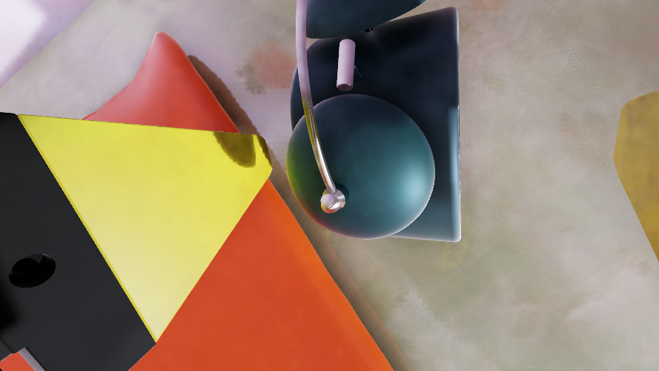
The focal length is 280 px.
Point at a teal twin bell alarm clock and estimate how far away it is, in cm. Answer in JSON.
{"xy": [344, 86], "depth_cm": 6.9}
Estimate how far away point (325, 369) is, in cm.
12.5
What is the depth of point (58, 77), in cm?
22.3
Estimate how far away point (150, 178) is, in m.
0.068
